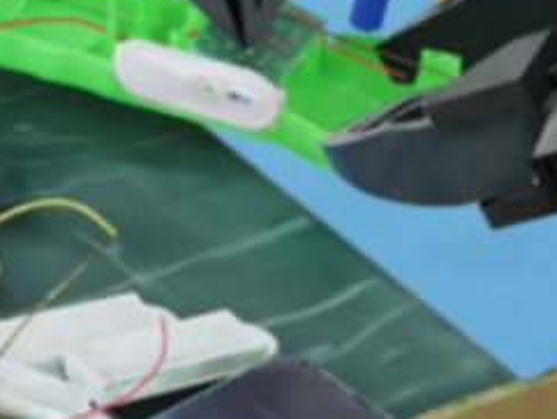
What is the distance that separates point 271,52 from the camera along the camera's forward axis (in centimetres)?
104.2

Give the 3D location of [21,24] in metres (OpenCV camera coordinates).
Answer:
(-0.073, -0.053, 1.077)

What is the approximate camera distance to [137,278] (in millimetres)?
1001

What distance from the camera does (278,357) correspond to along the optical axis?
958mm

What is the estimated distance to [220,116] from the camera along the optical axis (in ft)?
3.416

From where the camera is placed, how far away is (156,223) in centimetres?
102.2

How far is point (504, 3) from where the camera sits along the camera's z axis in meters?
1.040

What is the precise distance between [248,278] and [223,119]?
57 millimetres

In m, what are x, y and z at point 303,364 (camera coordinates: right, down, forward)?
(0.006, 0.039, 0.956)

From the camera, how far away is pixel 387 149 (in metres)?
0.992

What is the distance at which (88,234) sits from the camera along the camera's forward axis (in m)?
1.016
